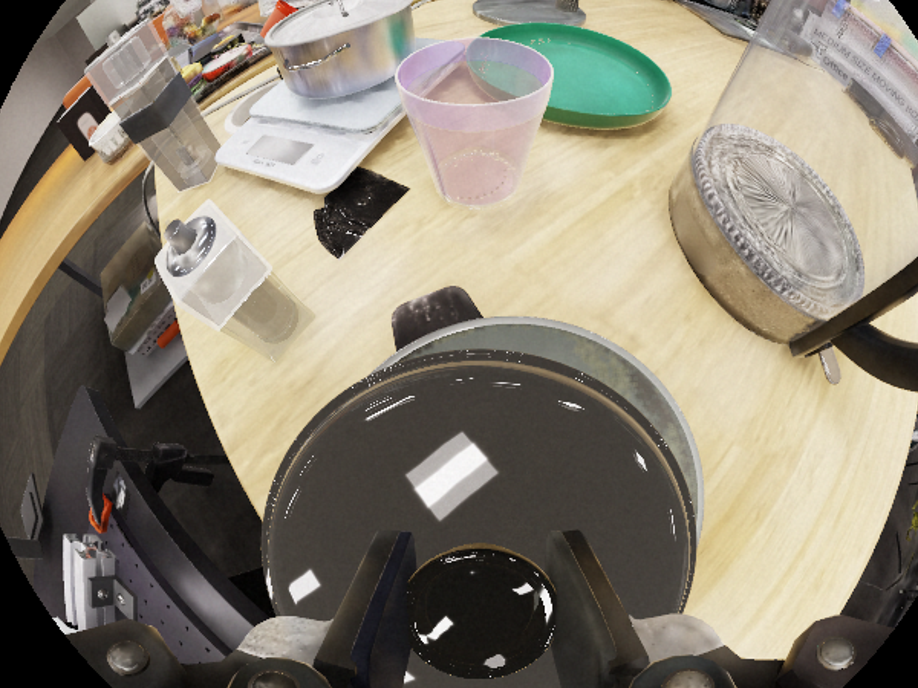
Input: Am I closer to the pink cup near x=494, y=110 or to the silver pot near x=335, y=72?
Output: The pink cup
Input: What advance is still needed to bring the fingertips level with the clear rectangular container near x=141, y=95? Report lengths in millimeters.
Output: 66 millimetres
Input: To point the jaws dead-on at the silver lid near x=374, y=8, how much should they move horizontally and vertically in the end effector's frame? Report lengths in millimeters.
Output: 76 millimetres left, then 283 millimetres up
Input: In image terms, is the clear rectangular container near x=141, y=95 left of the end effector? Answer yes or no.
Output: Yes
